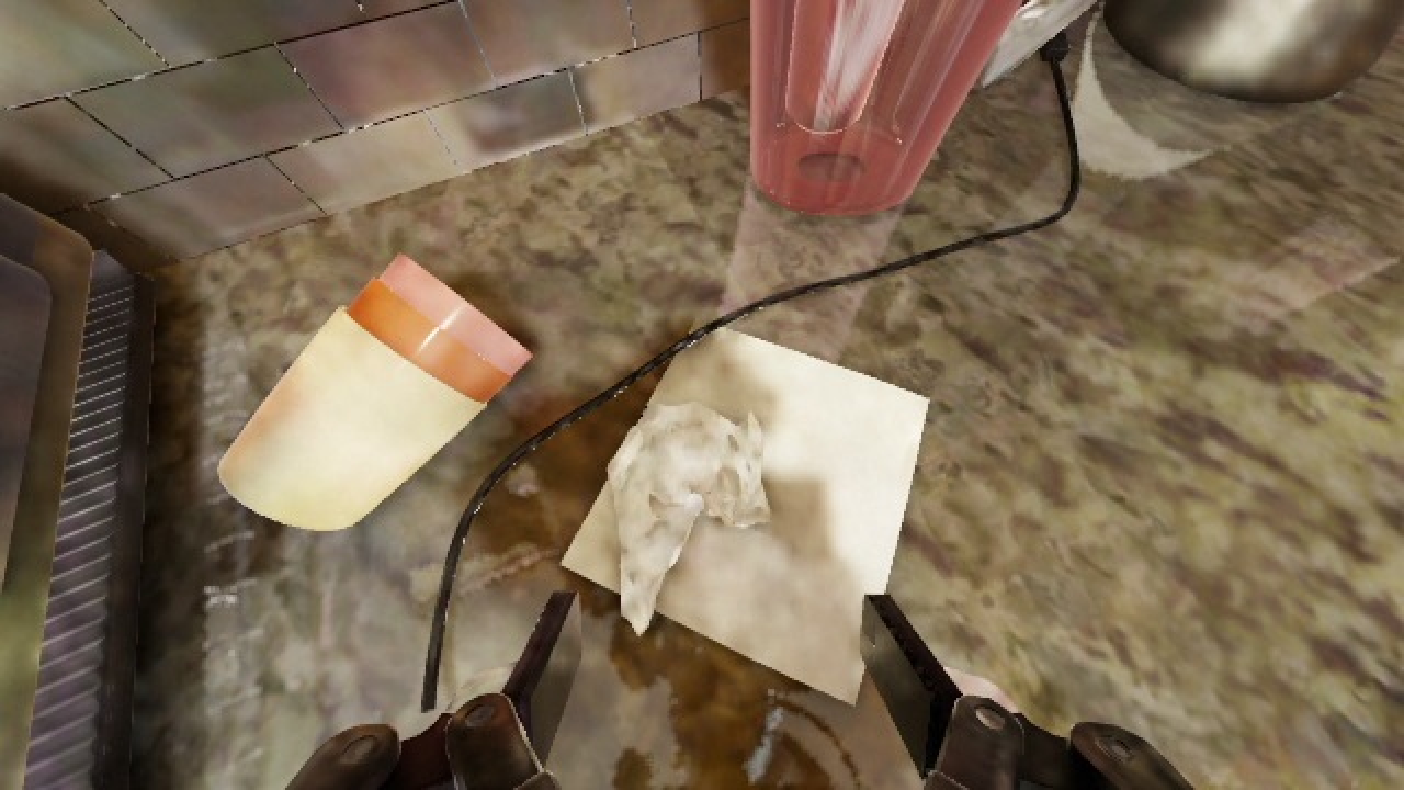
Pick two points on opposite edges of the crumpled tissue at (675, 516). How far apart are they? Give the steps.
Real size ≈ 7.1 cm
Endpoints: (618, 522), (769, 508)
Size in pixels = √((769 - 618)² + (522 - 508)²) = 152 px
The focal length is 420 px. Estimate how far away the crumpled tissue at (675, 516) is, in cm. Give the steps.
Distance = focal length · real size / size in pixels = 420 · 7.1 / 152 = 19.6 cm
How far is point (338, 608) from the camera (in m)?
0.204
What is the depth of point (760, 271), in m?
0.280
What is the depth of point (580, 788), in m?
0.175
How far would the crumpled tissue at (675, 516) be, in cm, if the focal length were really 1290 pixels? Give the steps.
Distance = focal length · real size / size in pixels = 1290 · 7.1 / 152 = 60.3 cm
